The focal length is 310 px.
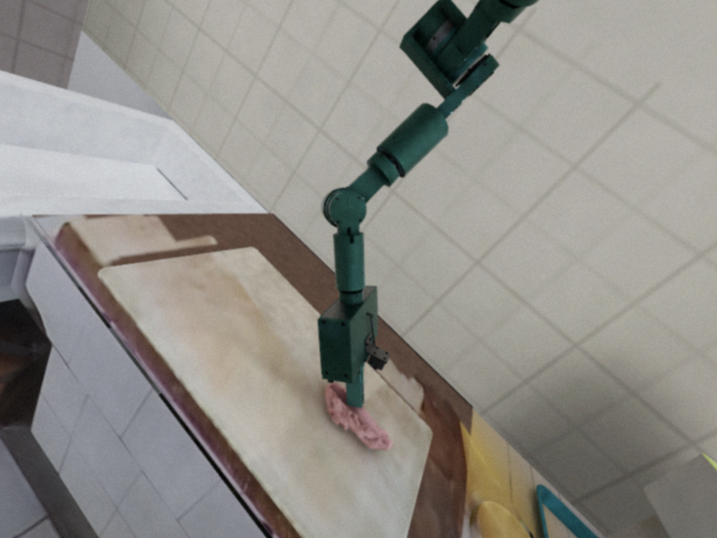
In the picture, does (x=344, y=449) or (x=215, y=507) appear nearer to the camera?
(x=215, y=507)

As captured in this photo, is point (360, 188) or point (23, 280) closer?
point (360, 188)

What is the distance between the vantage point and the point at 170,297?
19.16 inches

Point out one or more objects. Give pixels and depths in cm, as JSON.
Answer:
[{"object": "teal basket", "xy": [566, 517], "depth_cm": 77.7}]

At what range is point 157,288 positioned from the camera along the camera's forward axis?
1.588 ft

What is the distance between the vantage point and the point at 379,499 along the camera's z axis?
18.04 inches

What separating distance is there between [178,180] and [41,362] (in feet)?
2.315

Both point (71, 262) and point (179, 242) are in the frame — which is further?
point (179, 242)

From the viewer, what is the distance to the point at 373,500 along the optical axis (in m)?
0.451

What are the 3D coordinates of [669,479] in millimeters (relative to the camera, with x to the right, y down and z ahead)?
(712, 484, 760)

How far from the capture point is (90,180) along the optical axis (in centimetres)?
86.2

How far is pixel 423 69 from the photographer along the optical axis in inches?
17.98

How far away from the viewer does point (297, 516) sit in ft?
1.216

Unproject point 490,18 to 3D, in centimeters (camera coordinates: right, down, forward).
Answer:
(15.5, -29.6, 37.2)

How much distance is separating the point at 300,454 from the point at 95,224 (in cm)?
53.7

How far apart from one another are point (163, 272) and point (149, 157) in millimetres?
841

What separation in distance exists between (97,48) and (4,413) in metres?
1.408

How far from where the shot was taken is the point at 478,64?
1.449ft
